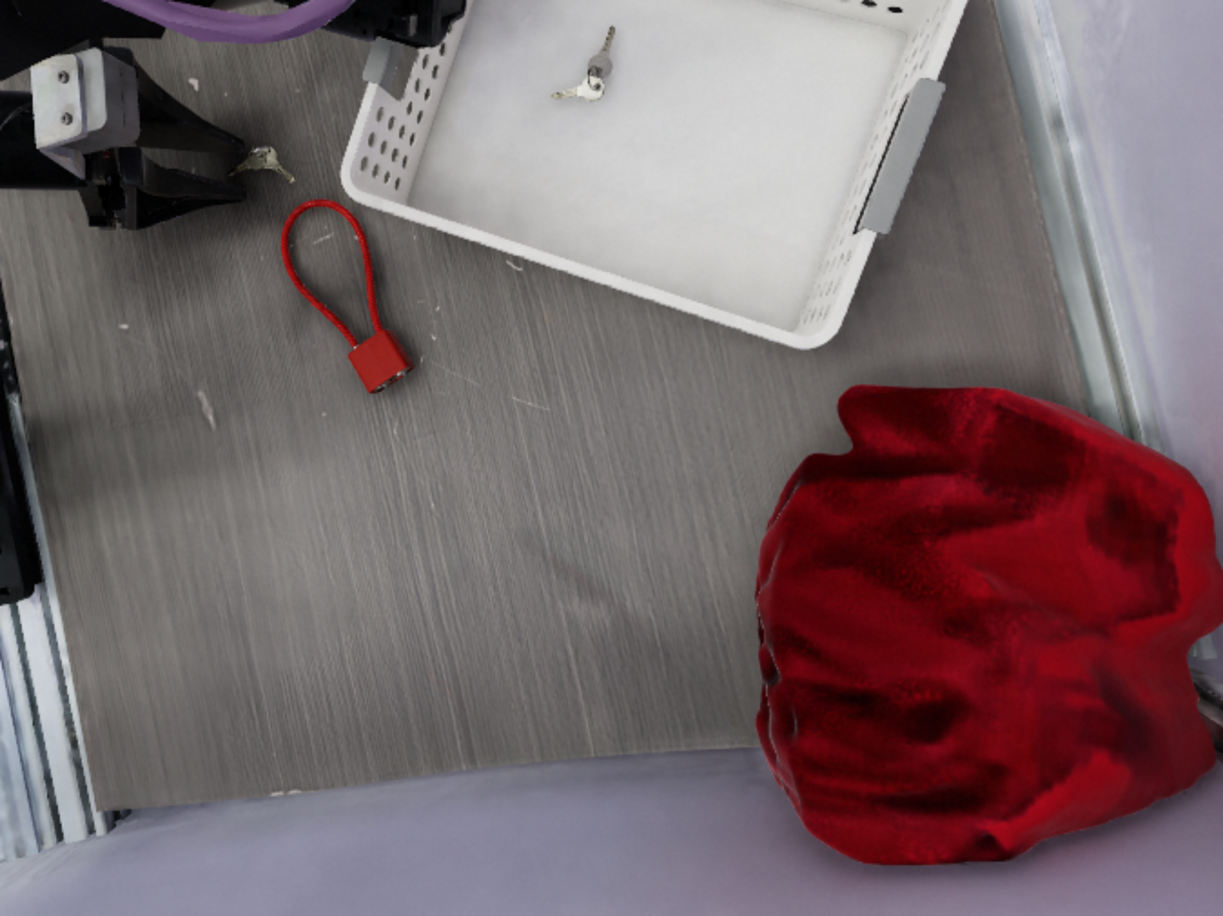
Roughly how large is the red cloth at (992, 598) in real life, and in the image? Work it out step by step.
Physical size ≈ 22.0 cm
Edges: (992, 388), (992, 861)
Size in pixels = 861 - 388 = 473 px
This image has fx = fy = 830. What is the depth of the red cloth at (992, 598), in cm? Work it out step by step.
Distance = focal length × physical size / size in pixels = 830 × 22.0 / 473 = 38.6 cm
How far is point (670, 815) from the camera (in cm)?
45.9
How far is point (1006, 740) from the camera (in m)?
0.370
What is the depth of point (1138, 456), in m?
0.434
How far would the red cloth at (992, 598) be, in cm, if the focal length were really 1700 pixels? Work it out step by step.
Distance = focal length × physical size / size in pixels = 1700 × 22.0 / 473 = 79.1 cm
